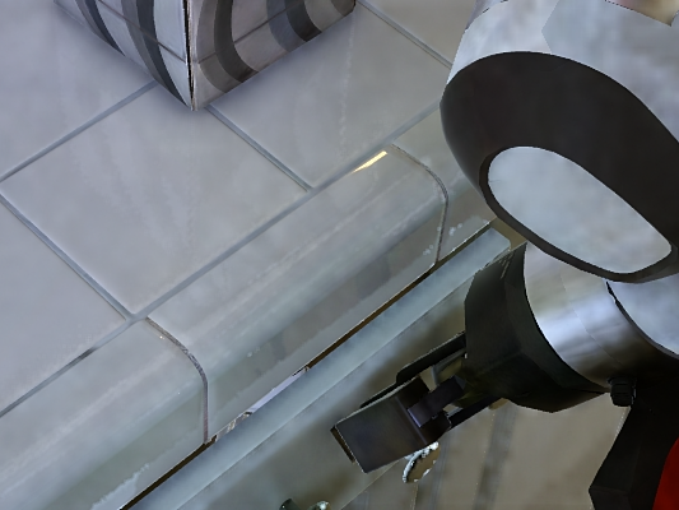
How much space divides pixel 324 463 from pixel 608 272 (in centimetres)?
28.1

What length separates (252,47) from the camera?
2.589 ft

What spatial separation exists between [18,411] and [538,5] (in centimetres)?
28.6

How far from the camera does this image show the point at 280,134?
785 mm

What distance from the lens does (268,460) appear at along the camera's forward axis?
29.92 inches

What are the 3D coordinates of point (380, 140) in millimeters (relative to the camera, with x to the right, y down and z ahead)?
(20, -56, 787)

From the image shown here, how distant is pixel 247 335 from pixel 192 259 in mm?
48

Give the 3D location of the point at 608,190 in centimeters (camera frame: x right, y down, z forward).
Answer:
(9.0, -2.2, 53.6)

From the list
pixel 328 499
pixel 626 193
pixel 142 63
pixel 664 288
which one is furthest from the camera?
pixel 328 499

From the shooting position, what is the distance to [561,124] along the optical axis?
1.730 feet

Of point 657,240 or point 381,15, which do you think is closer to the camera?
point 657,240

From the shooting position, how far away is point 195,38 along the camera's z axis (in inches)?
29.59

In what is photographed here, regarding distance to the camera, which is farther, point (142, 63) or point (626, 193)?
point (142, 63)

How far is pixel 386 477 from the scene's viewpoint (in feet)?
3.247

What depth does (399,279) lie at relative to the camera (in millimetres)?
790

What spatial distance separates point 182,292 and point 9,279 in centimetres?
7.8

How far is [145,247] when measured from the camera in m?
0.736

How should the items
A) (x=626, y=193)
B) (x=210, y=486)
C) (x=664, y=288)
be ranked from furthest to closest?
(x=210, y=486) → (x=664, y=288) → (x=626, y=193)

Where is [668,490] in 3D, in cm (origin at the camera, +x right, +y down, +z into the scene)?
(5.1, 3.6, 24.7)

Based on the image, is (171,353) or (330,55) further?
(330,55)

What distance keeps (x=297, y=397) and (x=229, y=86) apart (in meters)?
0.158

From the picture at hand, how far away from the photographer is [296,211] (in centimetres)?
75.5

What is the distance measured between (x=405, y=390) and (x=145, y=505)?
13.2 cm
